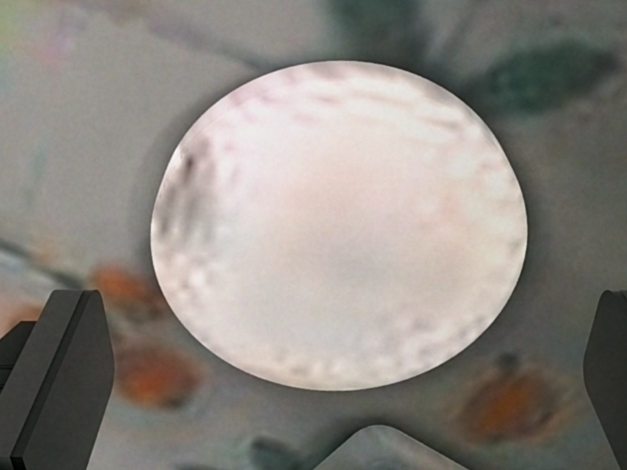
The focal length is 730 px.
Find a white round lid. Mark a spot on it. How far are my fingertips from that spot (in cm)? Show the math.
Where the fingertips would meet: at (349, 308), depth ≈ 13.2 cm
White round lid: at (279, 250), depth ≈ 14.6 cm
Ahead = object depth - fingertip depth = 14.6 - 13.2 = 1.4 cm
Right of the fingertips ≈ -1.3 cm
Down from the fingertips ≈ -1.0 cm
Straight-line distance = sqrt(ahead^2 + right^2 + down^2) = sqrt(1.4^2 + (-1.3)^2 + (-1.0)^2) = 2.2 cm
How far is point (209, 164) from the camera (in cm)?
13.5
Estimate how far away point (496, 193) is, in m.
0.139
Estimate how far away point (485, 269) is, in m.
0.149
